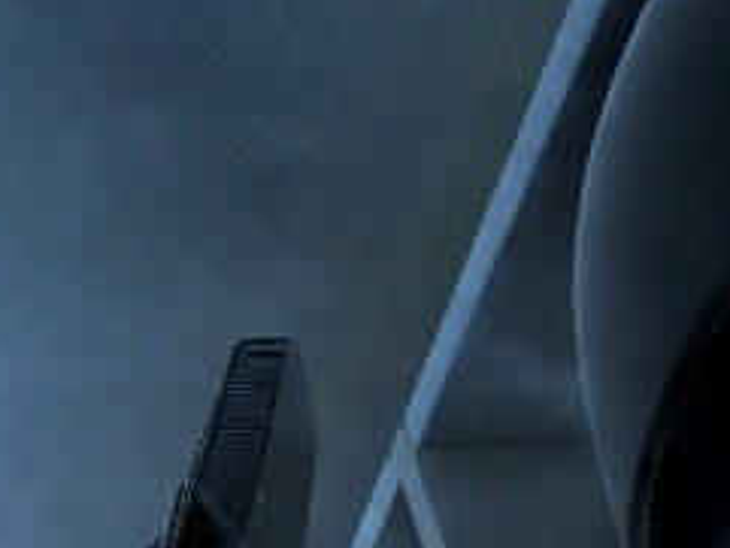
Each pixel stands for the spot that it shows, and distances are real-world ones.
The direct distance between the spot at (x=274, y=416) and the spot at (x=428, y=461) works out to 9.9 cm.
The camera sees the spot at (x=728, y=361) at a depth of 9.5 cm.
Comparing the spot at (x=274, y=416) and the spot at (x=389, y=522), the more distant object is the spot at (x=389, y=522).
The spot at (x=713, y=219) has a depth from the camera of 7.9 cm.
